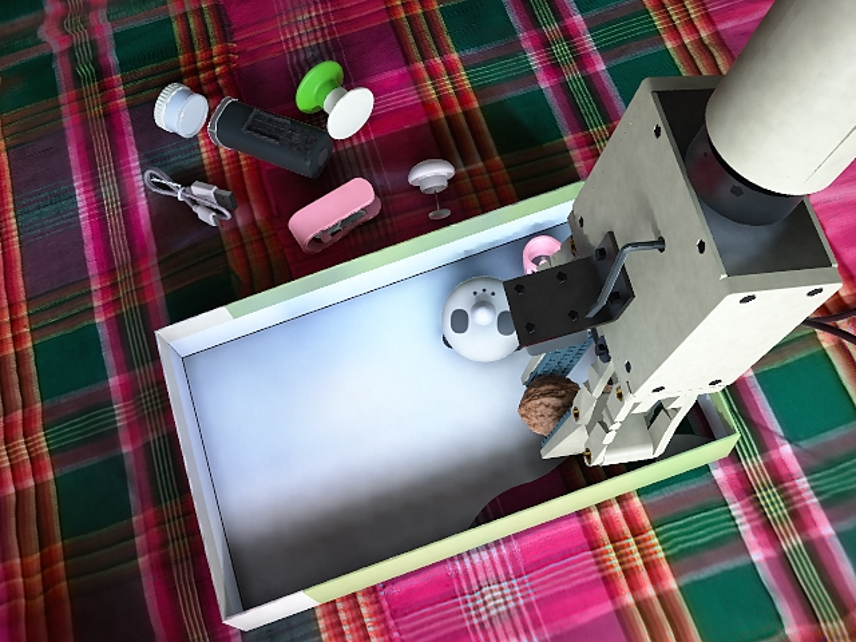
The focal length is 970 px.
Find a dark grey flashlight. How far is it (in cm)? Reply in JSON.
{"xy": [292, 138], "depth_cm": 55.2}
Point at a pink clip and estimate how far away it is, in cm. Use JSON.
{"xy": [351, 201], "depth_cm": 53.4}
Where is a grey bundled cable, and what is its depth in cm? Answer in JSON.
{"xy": [229, 202], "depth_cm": 55.3}
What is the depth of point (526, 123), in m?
0.566
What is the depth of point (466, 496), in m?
0.480
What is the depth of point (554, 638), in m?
0.449
